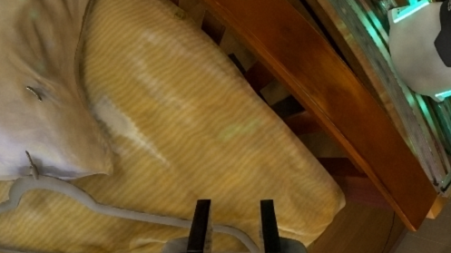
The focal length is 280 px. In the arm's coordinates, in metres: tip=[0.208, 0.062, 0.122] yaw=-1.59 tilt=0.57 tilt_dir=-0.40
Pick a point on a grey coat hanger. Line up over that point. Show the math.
Grey coat hanger: pixel (69, 187)
Spot straight below the gripper: (202, 181)
Gap right in the picture ≈ -0.137 m
Gap up in the picture ≈ -0.001 m
Picture right, in the arm's axes = (cos(yaw), sin(yaw)) = (cos(-1.59), sin(-1.59)) = (-0.019, -1.000)
Picture up, in the arm's axes = (-sin(yaw), cos(yaw)) = (1.000, -0.019)
Move = gap right × picture right + gap up × picture up = -0.137 × (-0.019, -1.000) + (-0.001) × (1.000, -0.019) = (0.002, 0.137) m
Goal = tip + move = (0.208, 0.062) + (0.002, 0.137) = (0.210, 0.199) m
Length of the move = √(0.002² + 0.137²) = 0.137 m
Already lined up (within 0.02 m)? 0.137 ≥ 0.02, so no
